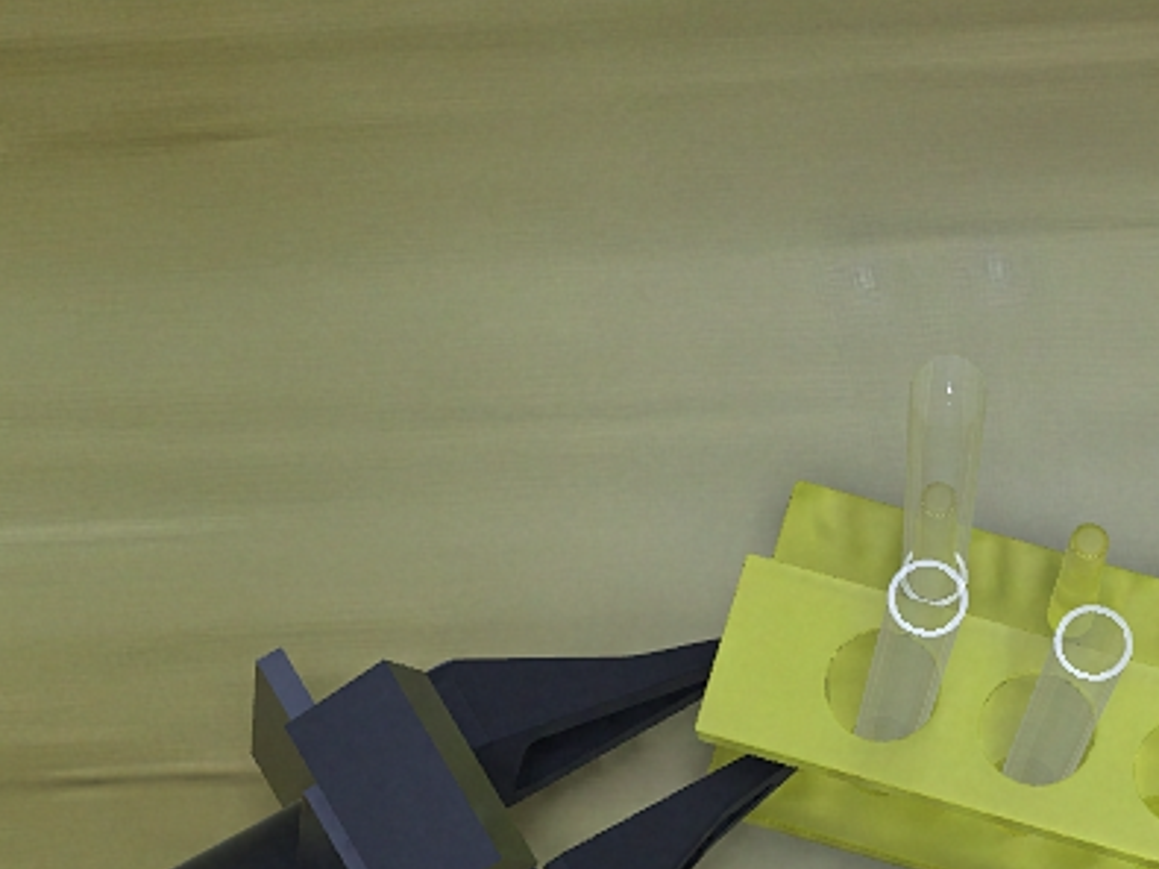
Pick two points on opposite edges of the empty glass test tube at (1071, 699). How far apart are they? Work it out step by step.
Physical size: about 1.4 cm
Edges: (1036, 682), (1099, 713)
Apparent size = sqrt((1099 - 1036)^2 + (713 - 682)^2) = 70 px
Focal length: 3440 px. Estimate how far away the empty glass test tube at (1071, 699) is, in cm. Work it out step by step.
Depth = focal length * physical size / apparent size = 3440 * 1.4 / 70 = 68.8 cm
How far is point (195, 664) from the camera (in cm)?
79.0
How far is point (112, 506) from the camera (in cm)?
80.0
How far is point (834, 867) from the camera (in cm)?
77.1
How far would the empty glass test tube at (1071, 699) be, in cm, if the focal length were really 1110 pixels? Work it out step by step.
Depth = focal length * physical size / apparent size = 1110 * 1.4 / 70 = 22.2 cm
